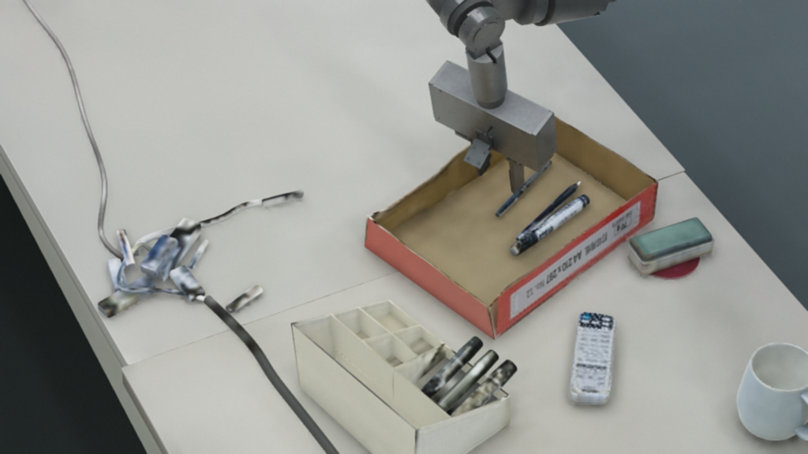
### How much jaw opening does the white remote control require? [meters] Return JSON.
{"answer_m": 0.05}

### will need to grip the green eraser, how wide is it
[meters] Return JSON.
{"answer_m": 0.05}

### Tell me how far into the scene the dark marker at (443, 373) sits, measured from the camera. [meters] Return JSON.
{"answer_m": 2.67}

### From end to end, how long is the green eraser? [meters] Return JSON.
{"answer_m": 0.12}

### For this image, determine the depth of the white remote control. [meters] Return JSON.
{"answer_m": 2.72}

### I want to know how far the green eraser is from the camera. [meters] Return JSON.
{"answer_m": 2.89}

